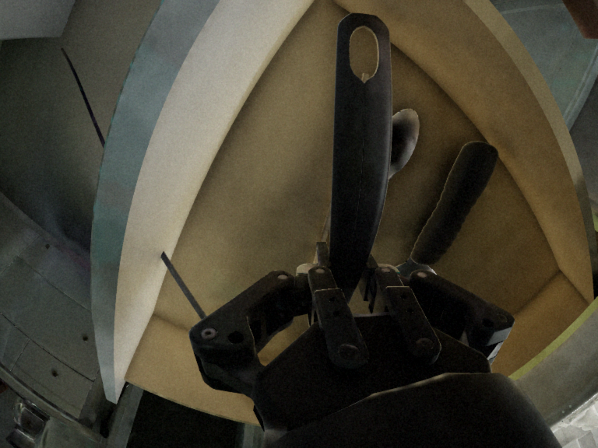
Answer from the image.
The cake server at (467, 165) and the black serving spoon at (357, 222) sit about 91 mm from each other.
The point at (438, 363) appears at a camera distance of 67 mm.
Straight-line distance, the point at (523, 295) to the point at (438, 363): 336 mm.
